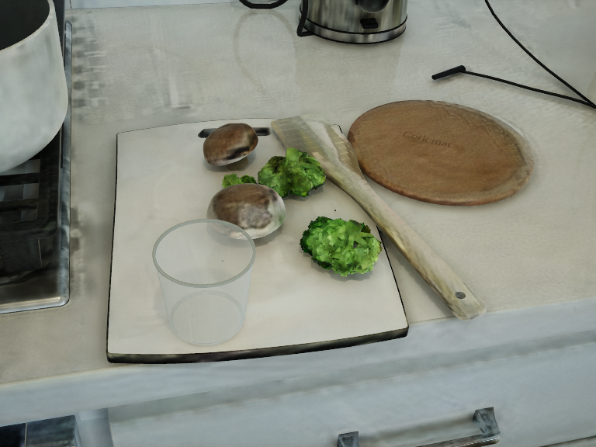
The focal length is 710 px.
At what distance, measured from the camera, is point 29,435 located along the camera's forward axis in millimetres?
538

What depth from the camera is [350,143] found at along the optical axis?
691 millimetres

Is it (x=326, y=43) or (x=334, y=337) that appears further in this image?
(x=326, y=43)

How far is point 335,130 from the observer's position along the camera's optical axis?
707 millimetres

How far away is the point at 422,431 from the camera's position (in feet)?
2.147

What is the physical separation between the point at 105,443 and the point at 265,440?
133mm

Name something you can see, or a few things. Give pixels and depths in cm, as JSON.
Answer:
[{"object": "brown mushroom", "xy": [228, 136], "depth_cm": 63.3}, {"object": "broccoli", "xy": [280, 173], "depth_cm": 61.7}, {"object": "clear container", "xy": [197, 288], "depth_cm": 44.3}, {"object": "hob grate", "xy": [16, 238], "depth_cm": 51.9}, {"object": "wooden utensil", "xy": [334, 152], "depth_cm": 67.7}, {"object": "green vegetable", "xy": [337, 253], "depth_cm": 53.8}]

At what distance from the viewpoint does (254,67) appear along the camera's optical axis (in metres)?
0.843

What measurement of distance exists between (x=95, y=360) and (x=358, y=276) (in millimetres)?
205

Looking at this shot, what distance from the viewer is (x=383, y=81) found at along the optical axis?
2.729ft

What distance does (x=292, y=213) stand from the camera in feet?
2.004

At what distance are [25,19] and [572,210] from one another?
1.716ft

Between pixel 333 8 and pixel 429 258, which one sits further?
pixel 333 8

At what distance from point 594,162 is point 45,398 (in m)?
0.559

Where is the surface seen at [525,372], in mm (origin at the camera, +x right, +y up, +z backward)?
(205, -134, -635)

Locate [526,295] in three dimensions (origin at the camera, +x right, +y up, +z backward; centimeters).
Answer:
(18.1, -5.7, -55.9)

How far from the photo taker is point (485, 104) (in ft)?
2.630

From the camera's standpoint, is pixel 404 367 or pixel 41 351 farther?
pixel 404 367
